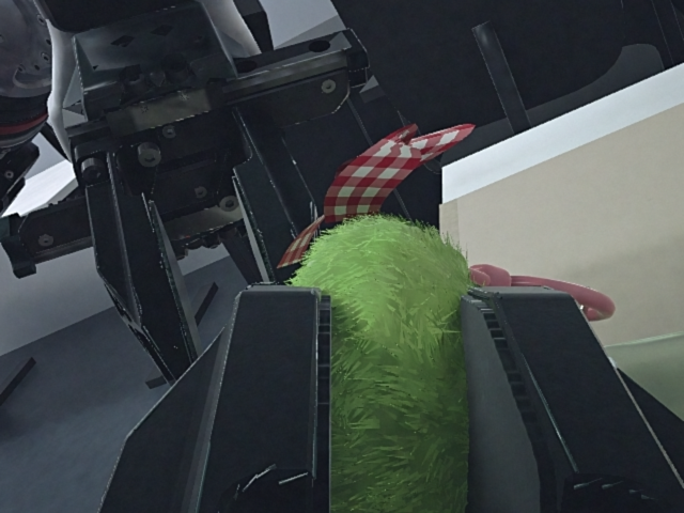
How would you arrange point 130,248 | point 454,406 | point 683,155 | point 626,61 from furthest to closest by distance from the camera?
1. point 626,61
2. point 683,155
3. point 130,248
4. point 454,406

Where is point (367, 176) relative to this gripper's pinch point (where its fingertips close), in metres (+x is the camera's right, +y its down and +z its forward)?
(-0.002, -0.016, 0.002)

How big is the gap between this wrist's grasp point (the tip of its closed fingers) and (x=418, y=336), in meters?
0.025

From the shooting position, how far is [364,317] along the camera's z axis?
78 millimetres

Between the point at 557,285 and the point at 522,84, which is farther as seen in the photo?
the point at 522,84

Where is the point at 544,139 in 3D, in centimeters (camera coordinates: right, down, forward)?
(18.9, -10.9, 72.2)

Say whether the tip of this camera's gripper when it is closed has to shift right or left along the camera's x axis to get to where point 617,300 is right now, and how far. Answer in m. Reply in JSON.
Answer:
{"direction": "right", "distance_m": 0.154}

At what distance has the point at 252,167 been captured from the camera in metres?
0.180

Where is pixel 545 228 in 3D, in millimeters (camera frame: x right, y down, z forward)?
(149, -21, 568)

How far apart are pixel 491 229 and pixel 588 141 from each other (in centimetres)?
13.7

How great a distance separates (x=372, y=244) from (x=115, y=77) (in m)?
0.119

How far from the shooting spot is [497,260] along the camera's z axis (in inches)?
22.11

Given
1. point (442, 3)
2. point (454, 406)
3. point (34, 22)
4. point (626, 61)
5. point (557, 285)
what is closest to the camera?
point (454, 406)

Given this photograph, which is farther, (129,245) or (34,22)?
(34,22)

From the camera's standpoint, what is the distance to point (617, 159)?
23.91 inches

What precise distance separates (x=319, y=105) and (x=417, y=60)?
129.6cm

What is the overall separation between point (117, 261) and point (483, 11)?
1304 mm

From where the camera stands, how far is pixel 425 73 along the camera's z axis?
146.5cm

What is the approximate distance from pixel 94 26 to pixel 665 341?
0.149m

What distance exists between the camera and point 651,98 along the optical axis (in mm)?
683

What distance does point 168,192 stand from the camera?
8.32 inches

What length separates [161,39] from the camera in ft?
0.626

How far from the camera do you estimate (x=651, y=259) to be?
1.540 feet

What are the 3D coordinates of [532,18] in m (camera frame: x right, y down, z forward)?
(0.334, -0.416, 1.355)

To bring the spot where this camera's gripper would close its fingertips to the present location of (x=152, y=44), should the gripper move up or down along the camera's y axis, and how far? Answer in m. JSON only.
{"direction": "up", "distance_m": 0.057}

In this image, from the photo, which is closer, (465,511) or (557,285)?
(465,511)

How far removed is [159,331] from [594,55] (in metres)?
1.363
